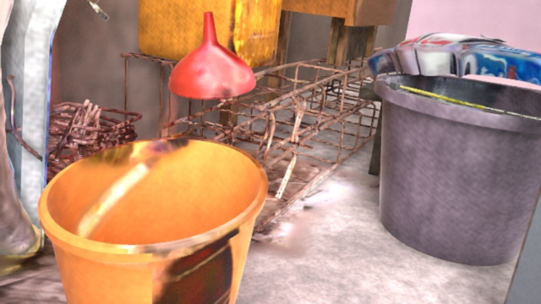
Q1. Which is nearer to us in this shot, the surface at (x=416, y=153) or the surface at (x=336, y=116)?
A1. the surface at (x=416, y=153)

Q2. Where along the depth axis is the rusty rebar grid at (x=294, y=134), counting from the camera, in inches?
A2. about 33.0 inches

Q3. What's the length of the vector from the rusty rebar grid at (x=294, y=134) to the orange bucket at (x=95, y=214), in inches?
A3. about 15.9 inches

Q4. Q: distance between the red funnel at (x=210, y=70) and the surface at (x=143, y=17), in inches?
A4. about 11.5 inches

Q5. Please determine how far apart the surface at (x=227, y=15) and the surface at (x=336, y=116) are. Answer in inches.
A5. about 14.4 inches

Q6. Which is closest to the camera between the surface at (x=227, y=15) and the orange bucket at (x=95, y=214)?
A6. the orange bucket at (x=95, y=214)

Q7. Give me the range from the camera to the surface at (x=175, y=37). Answer in inches.
A7. about 36.0 inches

Q8. Report the point-to-point distance between the surface at (x=416, y=153) and the surface at (x=175, y=37). Answer in inches.
A8. about 20.1 inches

